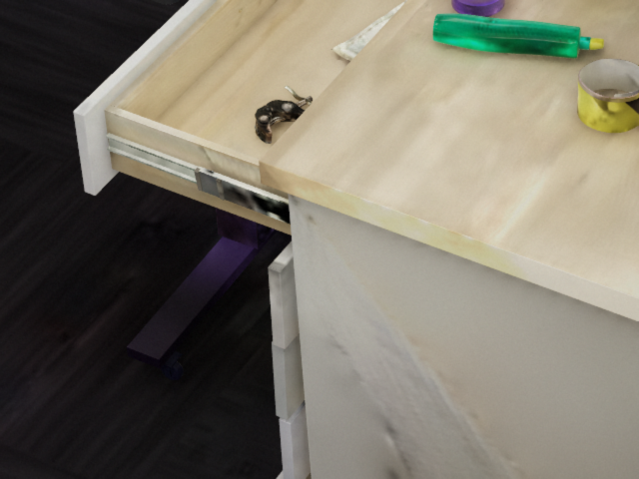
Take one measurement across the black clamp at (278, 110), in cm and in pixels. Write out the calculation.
Physical span ≈ 3.8 cm
Endpoints: (270, 101), (289, 121)
Apparent span = sqrt((289 - 270)^2 + (121 - 101)^2) = 28 px
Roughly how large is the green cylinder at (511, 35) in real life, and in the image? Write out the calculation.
Physical span ≈ 20.1 cm
Endpoints: (433, 28), (590, 44)
Apparent span = sqrt((590 - 433)^2 + (44 - 28)^2) = 158 px
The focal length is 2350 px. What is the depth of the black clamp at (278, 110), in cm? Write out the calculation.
Distance from the camera = focal length * physical span / apparent span = 2350 * 3.8 / 28 = 318.9 cm
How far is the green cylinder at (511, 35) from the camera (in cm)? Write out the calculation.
Distance from the camera = focal length * physical span / apparent span = 2350 * 20.1 / 158 = 299.0 cm
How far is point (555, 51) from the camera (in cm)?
299.5
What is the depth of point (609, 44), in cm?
302.6
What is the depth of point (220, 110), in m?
3.20
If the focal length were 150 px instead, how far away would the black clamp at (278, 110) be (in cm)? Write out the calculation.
Distance from the camera = focal length * physical span / apparent span = 150 * 3.8 / 28 = 20.4 cm
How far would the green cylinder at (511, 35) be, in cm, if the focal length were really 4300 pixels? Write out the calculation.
Distance from the camera = focal length * physical span / apparent span = 4300 * 20.1 / 158 = 547.0 cm
